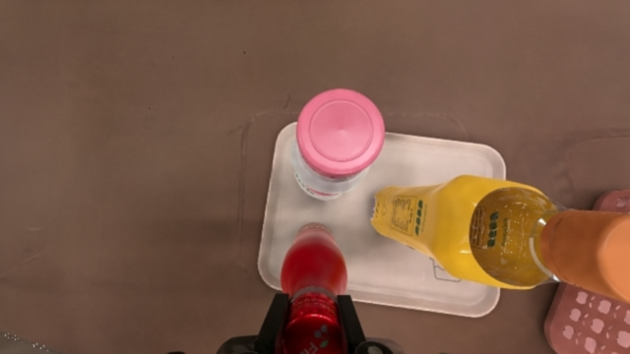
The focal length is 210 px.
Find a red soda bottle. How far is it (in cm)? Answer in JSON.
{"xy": [329, 271], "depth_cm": 12.7}
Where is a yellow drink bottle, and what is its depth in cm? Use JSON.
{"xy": [433, 219], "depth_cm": 13.4}
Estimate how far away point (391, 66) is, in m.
0.30
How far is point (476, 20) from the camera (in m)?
0.31
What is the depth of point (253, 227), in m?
0.28
